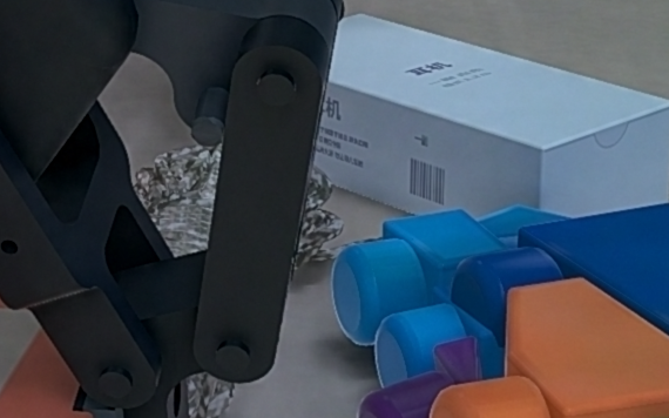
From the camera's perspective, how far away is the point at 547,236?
1.666ft

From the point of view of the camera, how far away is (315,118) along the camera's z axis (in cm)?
28.0

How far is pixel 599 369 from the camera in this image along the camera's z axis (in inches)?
17.27

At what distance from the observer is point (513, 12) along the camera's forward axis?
0.842 meters

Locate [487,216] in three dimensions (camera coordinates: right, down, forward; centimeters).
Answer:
(4.2, 0.2, 58.1)

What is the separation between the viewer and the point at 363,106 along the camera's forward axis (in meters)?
0.636

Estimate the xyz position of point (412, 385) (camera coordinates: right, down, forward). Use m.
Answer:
(0.017, 0.039, 0.466)

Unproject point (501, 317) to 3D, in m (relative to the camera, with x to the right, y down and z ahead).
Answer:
(0.038, 0.025, 0.488)

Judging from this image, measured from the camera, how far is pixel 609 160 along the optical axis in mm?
610

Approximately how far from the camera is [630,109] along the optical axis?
2.026 feet

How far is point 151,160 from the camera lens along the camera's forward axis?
676mm

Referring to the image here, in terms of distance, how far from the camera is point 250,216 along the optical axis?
0.956 feet
